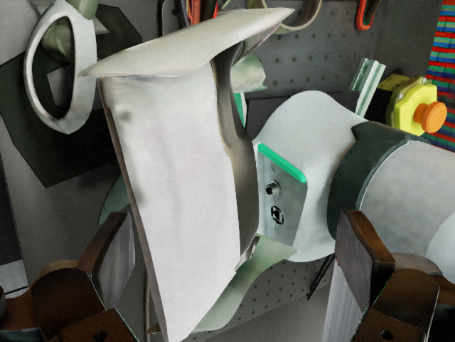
Query: Move the jaws to point at the white curved shell located at (181, 162): how far each way? Reply in plain English.
Result: Shift it 2.5 cm left and 1.1 cm up.
Query: How far forward until the jaws are level with the wide hollow ring located at (304, 21)? Reply in plain English.
Result: 30.9 cm forward.
Query: how should the end effector move to reach the surface at (210, 165), relative to itself
Reply in plain English.
Result: It's 1.2 cm left, 0.5 cm up and 5.0 cm forward.
Query: Give me the in-plane correction for aiming the gripper at the wide hollow ring located at (304, 21). Reply in plain English.
Result: You'd go 7.9 cm right and 7.2 cm up.
Query: State the distance between the gripper fingertips and the surface at (135, 303). Reply in plain English.
Result: I'd put it at 38.6 cm.
